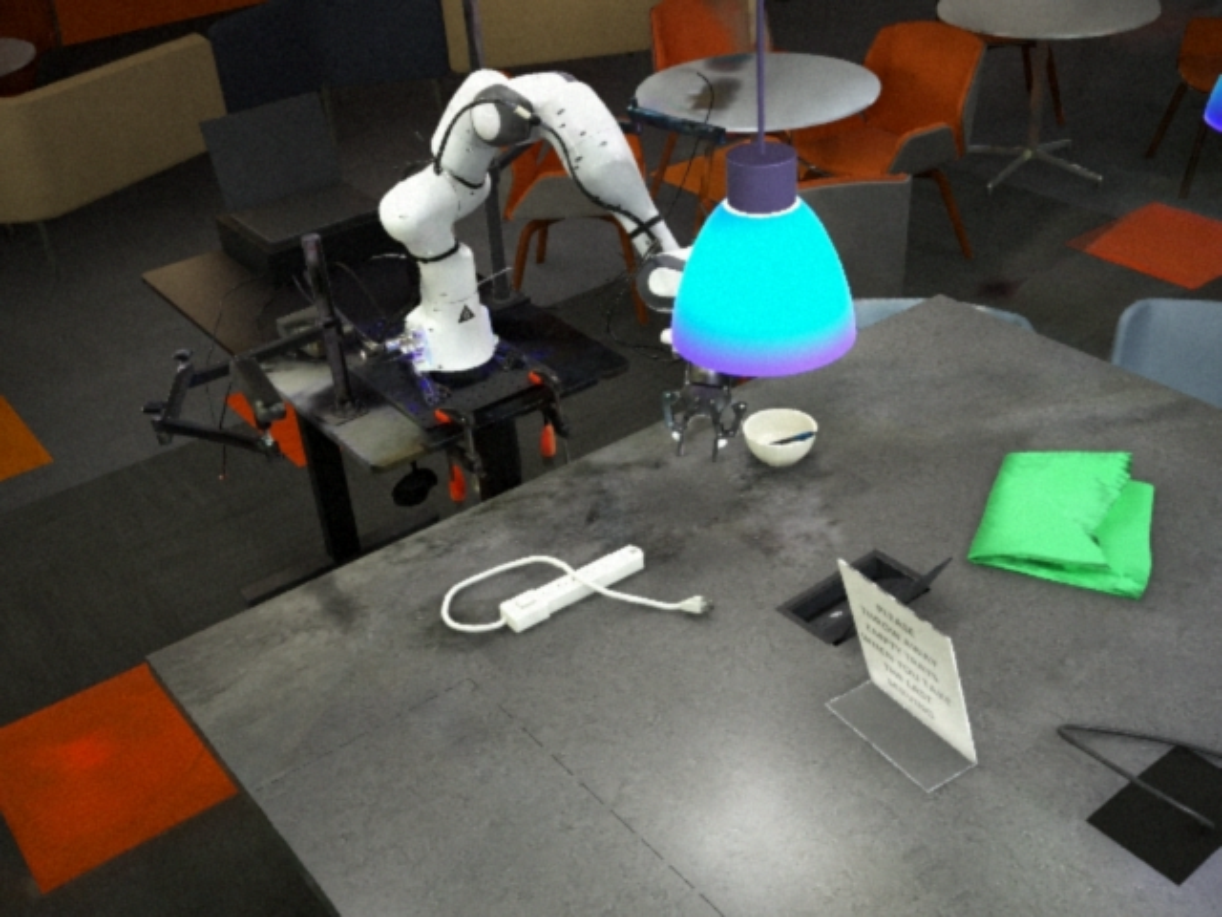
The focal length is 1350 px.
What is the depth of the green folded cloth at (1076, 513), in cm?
210.7
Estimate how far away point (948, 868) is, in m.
1.64
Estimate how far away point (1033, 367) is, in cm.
266.1
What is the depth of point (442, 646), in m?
2.06
